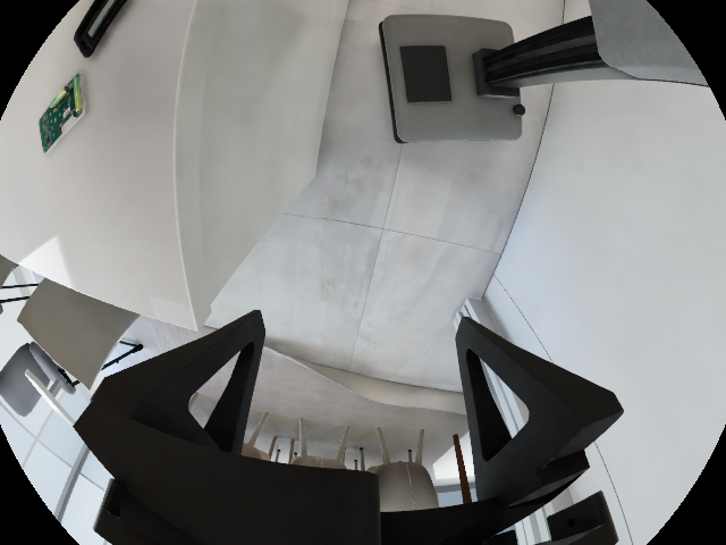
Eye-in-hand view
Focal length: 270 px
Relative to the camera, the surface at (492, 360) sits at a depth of 8.3 centimetres.
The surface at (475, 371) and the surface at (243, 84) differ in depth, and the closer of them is the surface at (475, 371).
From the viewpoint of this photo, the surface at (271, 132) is 42.0 centimetres away.
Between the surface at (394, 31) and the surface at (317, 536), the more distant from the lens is the surface at (394, 31).
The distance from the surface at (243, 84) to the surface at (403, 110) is 64.0 centimetres.
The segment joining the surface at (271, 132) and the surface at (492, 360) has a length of 48.4 centimetres.
